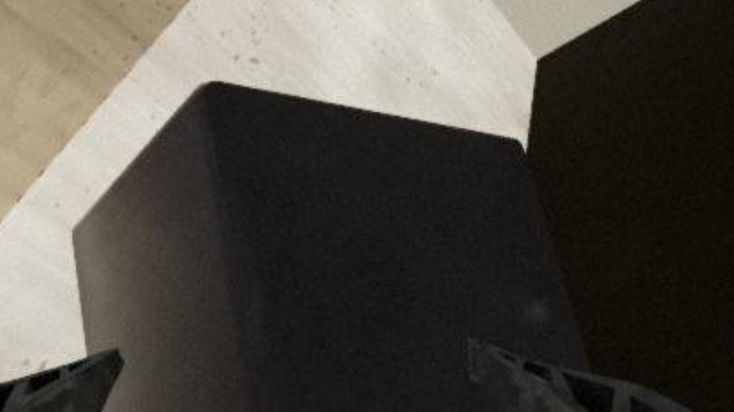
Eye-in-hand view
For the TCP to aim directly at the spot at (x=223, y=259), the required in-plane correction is 0.02 meters to the left and 0.03 meters up.
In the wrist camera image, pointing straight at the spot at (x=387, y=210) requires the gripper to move up.
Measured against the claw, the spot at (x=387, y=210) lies right.
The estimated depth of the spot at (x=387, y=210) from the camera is 0.16 meters.
